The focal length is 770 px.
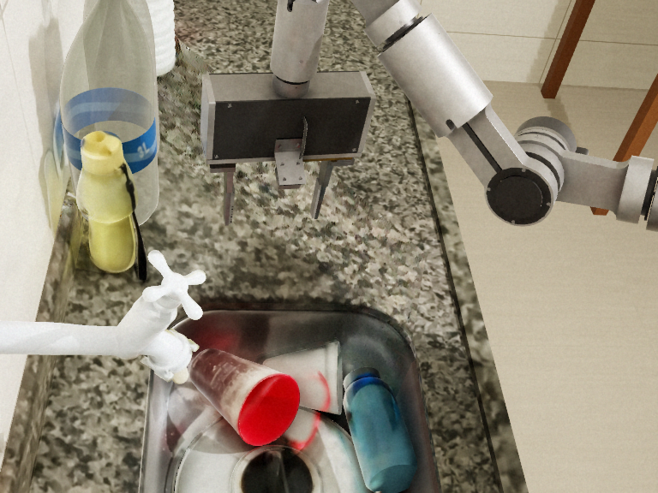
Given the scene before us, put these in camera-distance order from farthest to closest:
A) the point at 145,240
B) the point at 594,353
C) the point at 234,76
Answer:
the point at 594,353 → the point at 145,240 → the point at 234,76

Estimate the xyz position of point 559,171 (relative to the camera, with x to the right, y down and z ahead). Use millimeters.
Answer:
(210, -68, 702)

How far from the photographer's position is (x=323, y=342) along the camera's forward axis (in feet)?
3.24

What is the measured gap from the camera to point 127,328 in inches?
21.91

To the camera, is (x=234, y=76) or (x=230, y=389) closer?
(x=234, y=76)

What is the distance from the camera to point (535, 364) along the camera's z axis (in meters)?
2.01

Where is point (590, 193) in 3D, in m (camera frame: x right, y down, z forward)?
(0.241, -0.049, 0.712)

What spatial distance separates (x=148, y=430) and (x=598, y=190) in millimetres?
514

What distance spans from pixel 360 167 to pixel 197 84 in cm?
29.8

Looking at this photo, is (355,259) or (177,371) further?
(355,259)

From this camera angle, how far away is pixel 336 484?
2.897ft

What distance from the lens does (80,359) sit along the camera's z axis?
0.85 meters

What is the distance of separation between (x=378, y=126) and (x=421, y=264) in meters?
0.28

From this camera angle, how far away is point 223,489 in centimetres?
86.2

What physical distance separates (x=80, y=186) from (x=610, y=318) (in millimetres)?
1704

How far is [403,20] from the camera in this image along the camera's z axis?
643 mm

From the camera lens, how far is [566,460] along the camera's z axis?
1835 mm
